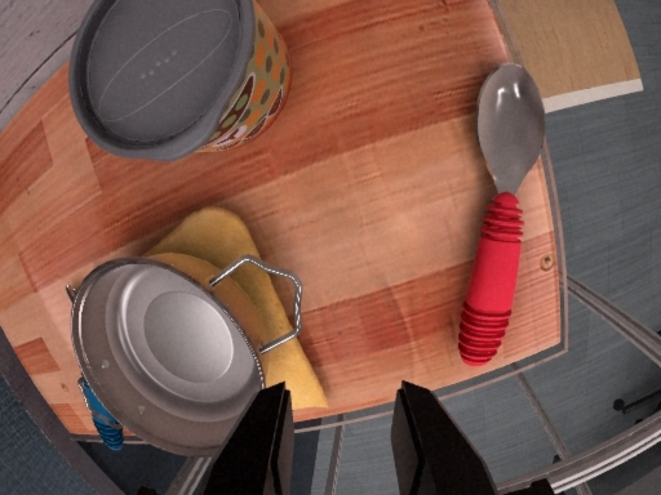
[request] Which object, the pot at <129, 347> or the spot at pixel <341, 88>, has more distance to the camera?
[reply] Of the pot at <129, 347> and the spot at pixel <341, 88>, the camera is farther from the pot at <129, 347>.
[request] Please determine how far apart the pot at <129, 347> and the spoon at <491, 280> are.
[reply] The distance of the pot at <129, 347> from the spoon at <491, 280> is about 187 mm.
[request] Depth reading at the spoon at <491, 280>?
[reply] The distance from the camera to the spoon at <491, 280> comes out to 131 mm.
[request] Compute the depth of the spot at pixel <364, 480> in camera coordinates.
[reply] Looking through the camera, the spot at pixel <364, 480> is about 1222 mm away.
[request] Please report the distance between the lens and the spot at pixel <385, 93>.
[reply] From where the picture was taken, the spot at pixel <385, 93> is about 130 mm away.
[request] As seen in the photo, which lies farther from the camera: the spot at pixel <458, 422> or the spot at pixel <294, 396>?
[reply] Between the spot at pixel <458, 422> and the spot at pixel <294, 396>, the greater distance from the camera belongs to the spot at pixel <458, 422>.
